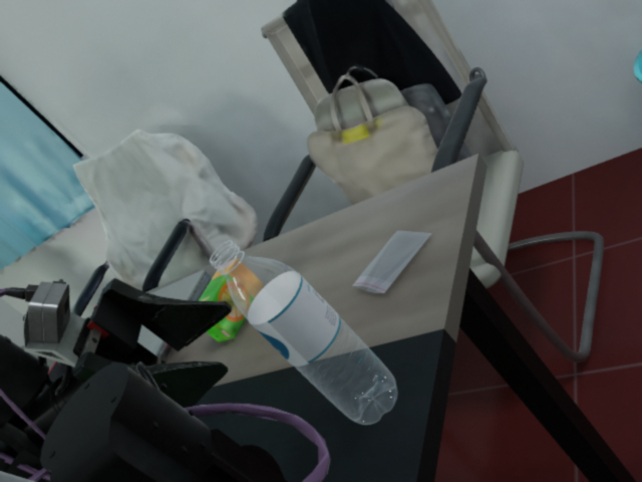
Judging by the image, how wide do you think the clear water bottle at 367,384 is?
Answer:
2.4 inches.
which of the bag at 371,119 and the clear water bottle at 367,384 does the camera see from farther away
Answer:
The bag.
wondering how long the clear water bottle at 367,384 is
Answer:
8.6 inches.
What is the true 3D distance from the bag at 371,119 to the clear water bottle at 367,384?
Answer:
37.7 inches.
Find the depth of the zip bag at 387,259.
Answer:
29.6 inches.
